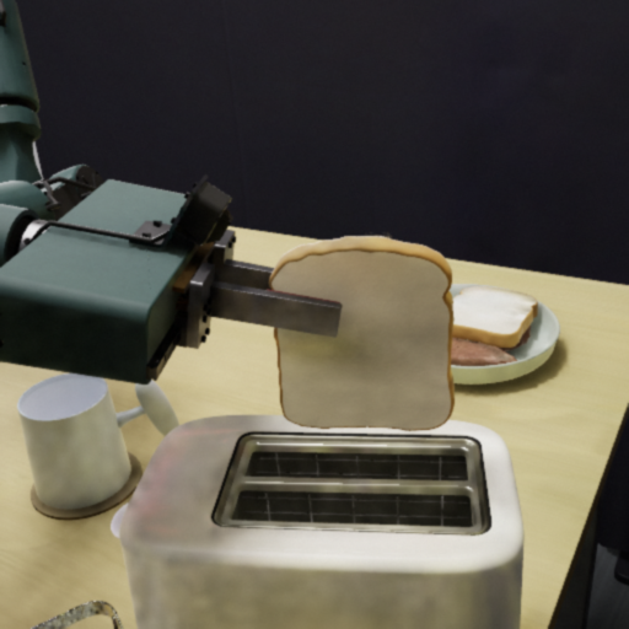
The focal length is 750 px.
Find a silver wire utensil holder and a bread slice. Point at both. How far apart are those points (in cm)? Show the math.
Silver wire utensil holder: at (73, 616), depth ≈ 43.0 cm
Bread slice: at (402, 297), depth ≈ 38.2 cm
Offset in the image plane ≈ 25.9 cm
Depth offset = 43.0 - 38.2 = 4.8 cm
Straight-line distance = sqrt(offset in the image plane^2 + depth offset^2) = sqrt(25.9^2 + 4.8^2) = 26.3 cm
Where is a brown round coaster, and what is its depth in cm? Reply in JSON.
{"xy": [129, 484], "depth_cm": 68.5}
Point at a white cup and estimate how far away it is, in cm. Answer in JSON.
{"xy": [73, 434], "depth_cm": 63.1}
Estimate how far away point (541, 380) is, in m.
0.80
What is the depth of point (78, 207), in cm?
41.3
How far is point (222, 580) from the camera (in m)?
0.38
